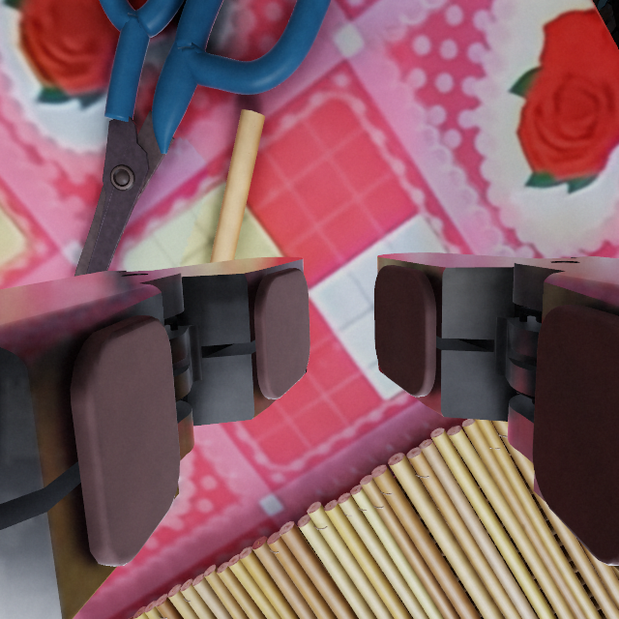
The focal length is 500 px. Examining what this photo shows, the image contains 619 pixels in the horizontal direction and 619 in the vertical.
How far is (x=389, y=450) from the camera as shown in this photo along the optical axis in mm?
234

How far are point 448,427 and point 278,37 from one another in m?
0.184

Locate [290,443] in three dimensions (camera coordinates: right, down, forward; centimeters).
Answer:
(-0.9, 6.3, 23.5)

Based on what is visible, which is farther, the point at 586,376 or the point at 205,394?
the point at 205,394

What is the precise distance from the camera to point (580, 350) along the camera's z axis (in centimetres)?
6.2

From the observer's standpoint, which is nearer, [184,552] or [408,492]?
[408,492]

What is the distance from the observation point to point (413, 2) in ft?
0.650

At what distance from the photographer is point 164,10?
0.632ft

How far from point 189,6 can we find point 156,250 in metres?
0.097

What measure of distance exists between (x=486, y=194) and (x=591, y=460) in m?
0.169

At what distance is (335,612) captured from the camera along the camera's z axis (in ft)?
0.770

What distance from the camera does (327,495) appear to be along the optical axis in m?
0.240

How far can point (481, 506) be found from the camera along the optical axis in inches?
8.74

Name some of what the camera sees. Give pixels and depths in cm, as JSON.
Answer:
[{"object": "blue handled scissors", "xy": [167, 110], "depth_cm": 19.8}, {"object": "loose bamboo stick", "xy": [250, 151], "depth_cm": 20.2}]

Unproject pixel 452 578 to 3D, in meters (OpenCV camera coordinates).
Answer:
(0.065, 0.124, 0.229)

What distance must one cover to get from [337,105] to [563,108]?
0.092 metres

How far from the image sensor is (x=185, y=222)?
21.8 centimetres

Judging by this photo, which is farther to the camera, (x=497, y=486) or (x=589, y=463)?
(x=497, y=486)
